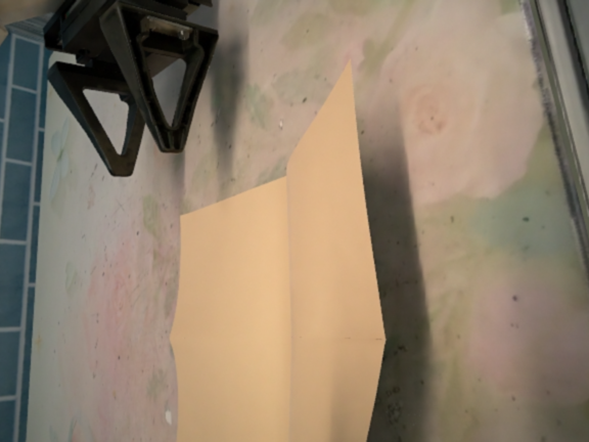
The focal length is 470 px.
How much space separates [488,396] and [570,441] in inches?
1.18

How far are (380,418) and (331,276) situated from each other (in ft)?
0.25

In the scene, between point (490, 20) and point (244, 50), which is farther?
point (244, 50)

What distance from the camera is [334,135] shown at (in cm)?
18.0

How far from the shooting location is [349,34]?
257mm

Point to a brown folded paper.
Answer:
(241, 386)

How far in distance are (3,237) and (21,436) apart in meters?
0.28

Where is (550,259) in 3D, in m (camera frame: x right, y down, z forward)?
(0.092, 0.014, 0.165)

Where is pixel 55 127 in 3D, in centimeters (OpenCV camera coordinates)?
(-34.4, -13.5, 69.9)

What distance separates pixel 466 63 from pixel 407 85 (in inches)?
1.21

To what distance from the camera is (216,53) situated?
36.7 centimetres

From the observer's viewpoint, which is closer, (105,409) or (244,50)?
(244,50)

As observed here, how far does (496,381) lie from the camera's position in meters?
0.17

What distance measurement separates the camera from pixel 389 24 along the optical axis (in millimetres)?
236

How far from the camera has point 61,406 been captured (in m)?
0.54

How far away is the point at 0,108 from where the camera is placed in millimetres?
741

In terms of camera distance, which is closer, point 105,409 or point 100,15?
point 100,15

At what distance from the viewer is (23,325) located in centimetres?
69.0
